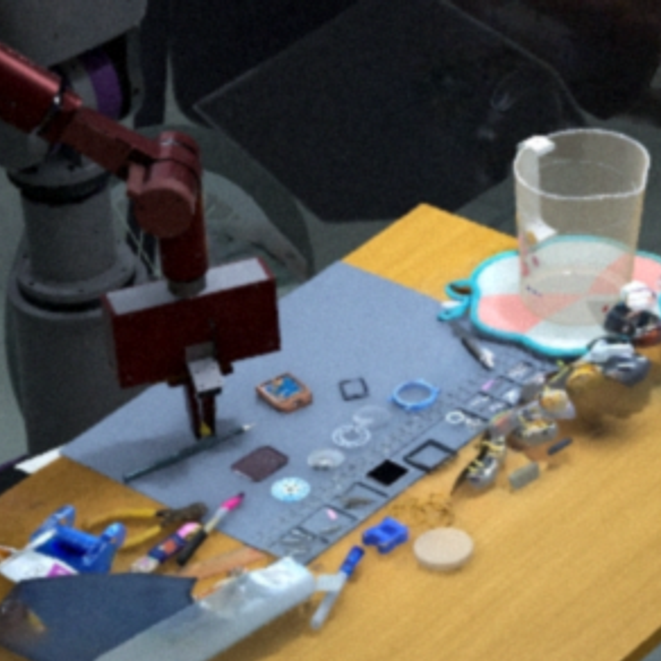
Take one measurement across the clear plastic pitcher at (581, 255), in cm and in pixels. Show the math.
True size: about 19.6 cm
Endpoints: (581, 129), (581, 325)
Size in the image = 325 - 129 = 196 px
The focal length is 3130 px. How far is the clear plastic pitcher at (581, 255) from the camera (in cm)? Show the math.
Distance = focal length * true size / size in the image = 3130 * 19.6 / 196 = 313.0 cm
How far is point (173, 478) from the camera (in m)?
2.995
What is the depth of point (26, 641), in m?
2.784
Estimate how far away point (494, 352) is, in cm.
311.4
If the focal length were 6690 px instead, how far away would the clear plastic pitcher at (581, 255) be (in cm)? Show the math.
Distance = focal length * true size / size in the image = 6690 * 19.6 / 196 = 669.0 cm
